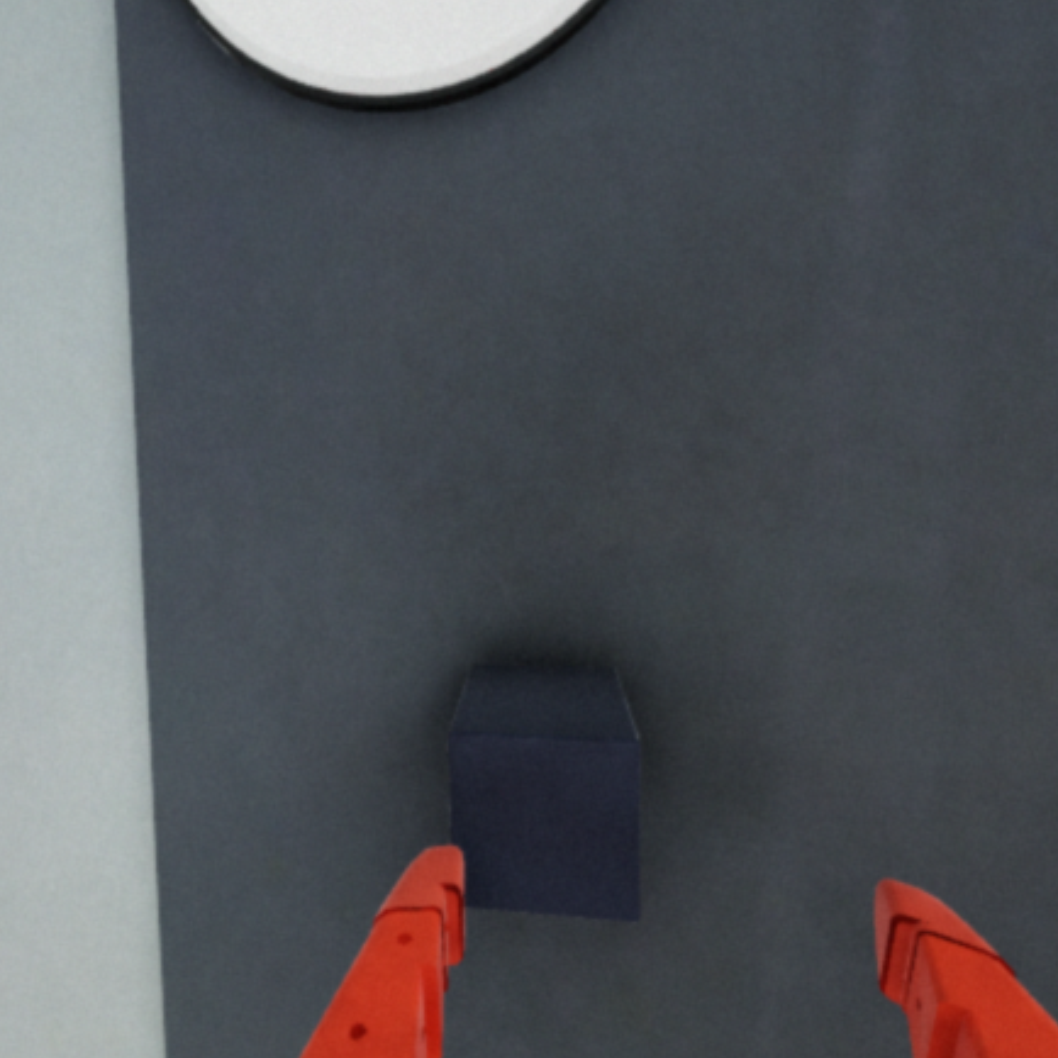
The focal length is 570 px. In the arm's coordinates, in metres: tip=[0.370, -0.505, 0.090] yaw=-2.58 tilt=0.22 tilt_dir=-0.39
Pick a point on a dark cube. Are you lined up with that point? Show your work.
Dark cube: at (520, 822)
Going straight down, the gripper lands at: (555, 830)
Error right in the image ≈ -0.005 m
Error up in the image ≈ 0.001 m
Image right, in the arm's axes = (cos(yaw), sin(yaw)) = (cos(-2.58), sin(-2.58)) = (-0.846, -0.533)
Image up, in the arm's axes = (-sin(yaw), cos(yaw)) = (0.533, -0.846)
Move = error right × image right + error up × image up = -0.005 × (-0.846, -0.533) + 0.001 × (0.533, -0.846) = (0.005, 0.002) m
New position = tip + move = (0.370, -0.505) + (0.005, 0.002) = (0.375, -0.503) m
Length of the move = √(0.005² + 0.002²) = 0.005 m
Lined up (within 0.02 m)? 0.005 < 0.02, so yes
